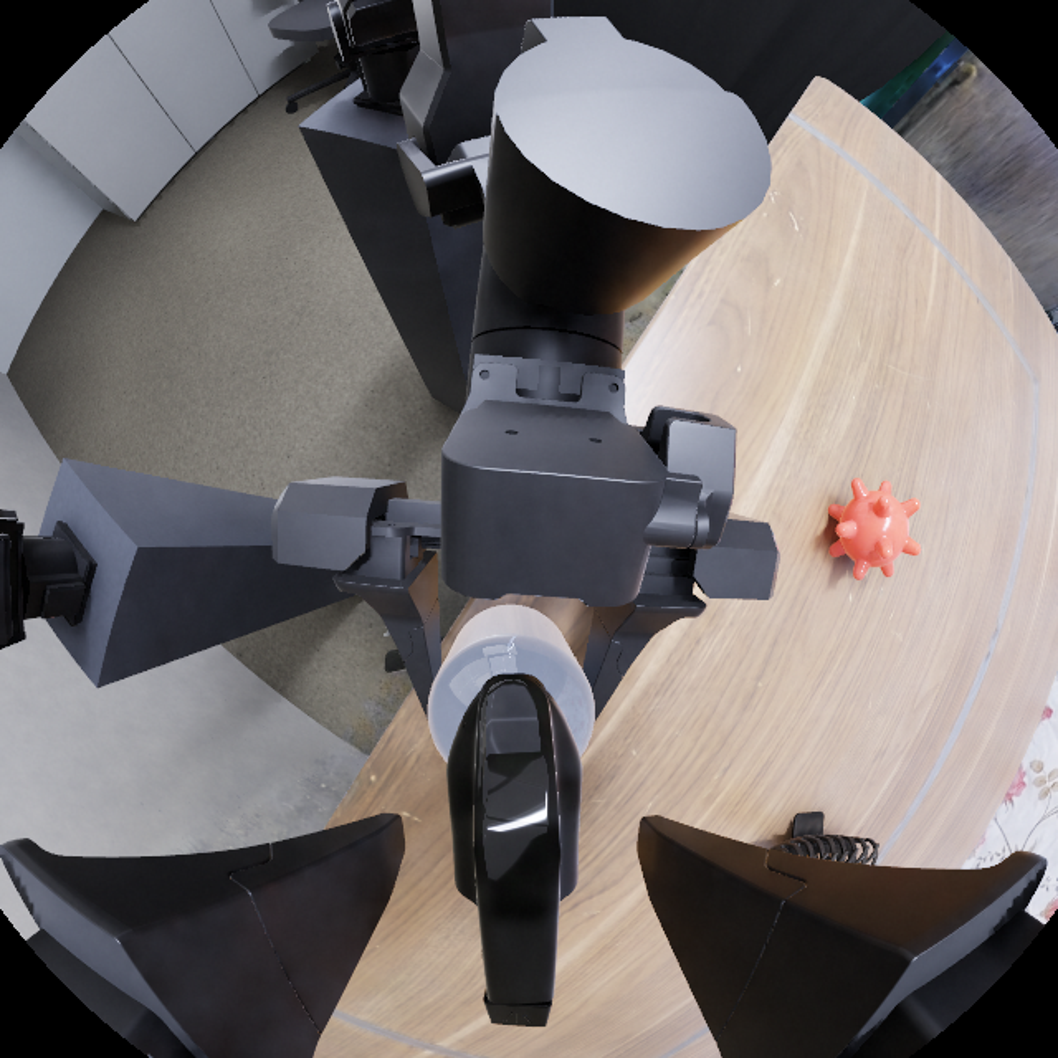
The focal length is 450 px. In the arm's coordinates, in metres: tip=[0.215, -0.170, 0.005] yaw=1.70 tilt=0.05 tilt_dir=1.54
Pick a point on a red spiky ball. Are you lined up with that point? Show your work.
Red spiky ball: at (881, 519)
Spot straight below the gripper: (518, 800)
Gap right in the picture: about 0.221 m
Gap up in the picture: about 0.075 m
Picture right, in the arm's axes = (cos(yaw), sin(yaw)) = (cos(1.70), sin(1.70)) = (-0.129, 0.992)
Picture up, in the arm's axes = (-sin(yaw), cos(yaw)) = (-0.992, -0.129)
Move = gap right * picture right + gap up * picture up = 0.221 * (-0.129, 0.992) + 0.075 * (-0.992, -0.129) = (-0.103, 0.210) m
Target = tip + move = (0.215, -0.170) + (-0.103, 0.210) = (0.112, 0.040) m
Distance to move = sqrt((-0.103)^2 + 0.210^2) = 0.234 m
Lined up (within 0.02 m)? 0.234 >= 0.02, so no
